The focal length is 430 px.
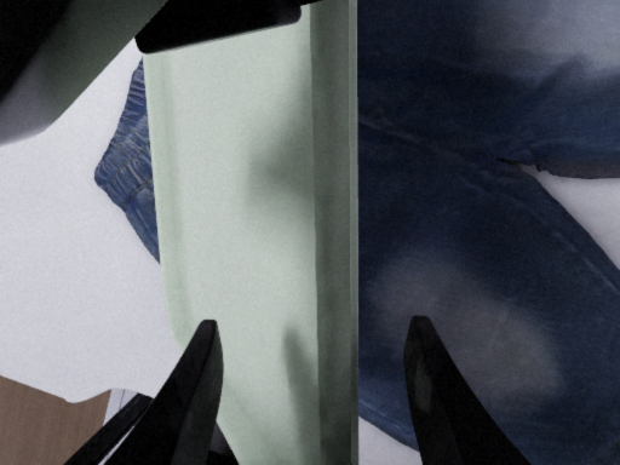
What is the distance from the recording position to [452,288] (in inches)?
13.87

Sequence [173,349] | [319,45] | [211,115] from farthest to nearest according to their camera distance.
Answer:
[173,349] → [211,115] → [319,45]

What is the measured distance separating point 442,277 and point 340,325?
0.880 ft

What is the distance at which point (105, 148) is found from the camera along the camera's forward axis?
385 millimetres

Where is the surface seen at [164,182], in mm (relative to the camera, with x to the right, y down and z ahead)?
(-109, -37, 321)

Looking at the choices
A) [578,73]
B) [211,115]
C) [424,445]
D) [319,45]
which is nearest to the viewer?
[319,45]

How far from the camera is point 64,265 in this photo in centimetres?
40.6

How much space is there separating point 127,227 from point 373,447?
30.0 cm

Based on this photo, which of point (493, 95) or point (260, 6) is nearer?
point (260, 6)

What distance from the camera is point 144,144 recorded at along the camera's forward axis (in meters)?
0.369

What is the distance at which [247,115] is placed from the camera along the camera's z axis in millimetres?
178

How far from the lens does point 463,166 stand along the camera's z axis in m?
0.336

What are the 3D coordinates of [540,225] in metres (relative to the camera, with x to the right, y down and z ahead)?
(0.182, -0.005, 0.339)

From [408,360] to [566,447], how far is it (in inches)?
12.97

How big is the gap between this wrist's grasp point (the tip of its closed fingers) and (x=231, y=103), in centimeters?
11.3

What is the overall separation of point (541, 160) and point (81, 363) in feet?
1.474

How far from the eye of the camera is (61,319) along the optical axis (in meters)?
0.414

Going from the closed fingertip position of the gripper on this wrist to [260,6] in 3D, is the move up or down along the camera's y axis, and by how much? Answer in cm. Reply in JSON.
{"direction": "up", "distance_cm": 4.9}

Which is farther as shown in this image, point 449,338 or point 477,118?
point 449,338

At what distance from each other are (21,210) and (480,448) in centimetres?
44.3

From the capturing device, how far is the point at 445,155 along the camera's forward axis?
33.8 cm

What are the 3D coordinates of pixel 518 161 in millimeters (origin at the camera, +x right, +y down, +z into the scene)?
(161, -55, 332)

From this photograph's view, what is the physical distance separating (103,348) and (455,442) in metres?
0.398

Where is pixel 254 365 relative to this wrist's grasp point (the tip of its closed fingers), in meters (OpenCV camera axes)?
(-0.029, 0.033, 0.069)

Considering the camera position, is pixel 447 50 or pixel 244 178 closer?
pixel 244 178

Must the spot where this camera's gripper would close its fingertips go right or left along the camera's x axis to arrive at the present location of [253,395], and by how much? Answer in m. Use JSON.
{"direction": "left", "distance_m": 0.030}

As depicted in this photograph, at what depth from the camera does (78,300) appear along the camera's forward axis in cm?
40.9
